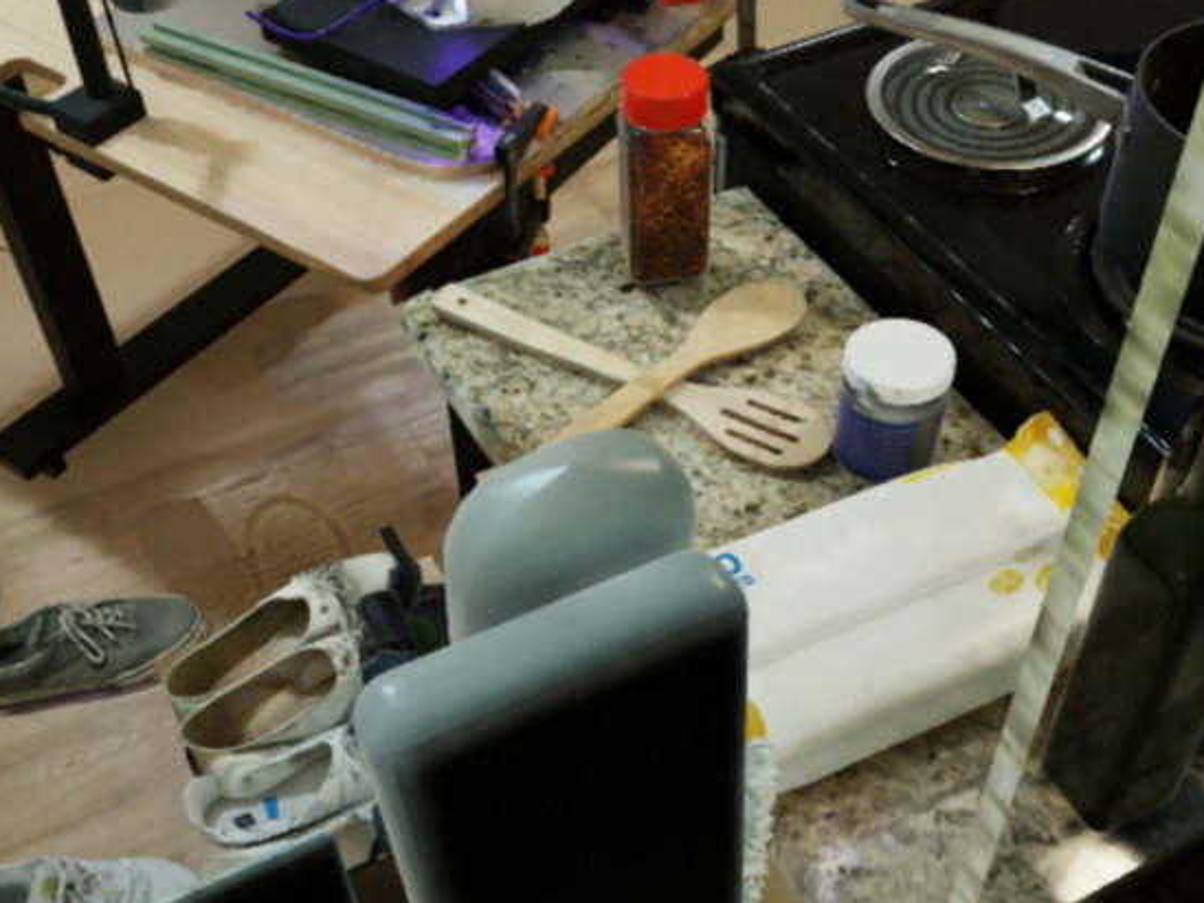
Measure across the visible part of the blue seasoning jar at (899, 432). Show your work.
Actual size ≈ 6.3 cm
Edges: (834, 422), (937, 439)
Size in pixels = sqrt((937 - 834)^2 + (439 - 422)^2) = 104 px
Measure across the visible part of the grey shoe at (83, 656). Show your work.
Actual size ≈ 11.2 cm
Edges: (72, 602), (90, 689)
Size in pixels = sqrt((90 - 72)^2 + (689 - 602)^2) = 89 px
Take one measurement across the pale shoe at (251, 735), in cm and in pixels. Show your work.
Actual size ≈ 17.1 cm
Edges: (191, 770), (362, 673)
Size in pixels = sqrt((362 - 191)^2 + (770 - 673)^2) = 197 px
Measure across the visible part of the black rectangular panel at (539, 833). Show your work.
Actual size ≈ 10.1 cm
Edges: (405, 889), (746, 748)
Size in pixels = sqrt((746 - 405)^2 + (889 - 748)^2) = 369 px
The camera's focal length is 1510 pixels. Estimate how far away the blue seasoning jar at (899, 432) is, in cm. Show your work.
Distance = focal length * actual size / size in pixels = 1510 * 6.3 / 104 = 91.5 cm
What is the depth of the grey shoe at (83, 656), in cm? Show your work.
Distance = focal length * actual size / size in pixels = 1510 * 11.2 / 89 = 190.0 cm
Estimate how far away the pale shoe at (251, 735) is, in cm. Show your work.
Distance = focal length * actual size / size in pixels = 1510 * 17.1 / 197 = 131.1 cm
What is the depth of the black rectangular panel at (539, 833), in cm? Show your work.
Distance = focal length * actual size / size in pixels = 1510 * 10.1 / 369 = 41.3 cm
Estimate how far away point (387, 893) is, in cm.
112.2
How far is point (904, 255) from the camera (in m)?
0.992
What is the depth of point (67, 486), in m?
2.114
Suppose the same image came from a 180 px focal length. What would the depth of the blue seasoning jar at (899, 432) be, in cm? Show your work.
Distance = focal length * actual size / size in pixels = 180 * 6.3 / 104 = 10.9 cm
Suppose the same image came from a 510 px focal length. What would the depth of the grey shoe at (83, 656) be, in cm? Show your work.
Distance = focal length * actual size / size in pixels = 510 * 11.2 / 89 = 64.2 cm
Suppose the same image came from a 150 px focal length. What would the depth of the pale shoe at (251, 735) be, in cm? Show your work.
Distance = focal length * actual size / size in pixels = 150 * 17.1 / 197 = 13.0 cm
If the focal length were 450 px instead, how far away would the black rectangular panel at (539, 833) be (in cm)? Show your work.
Distance = focal length * actual size / size in pixels = 450 * 10.1 / 369 = 12.3 cm
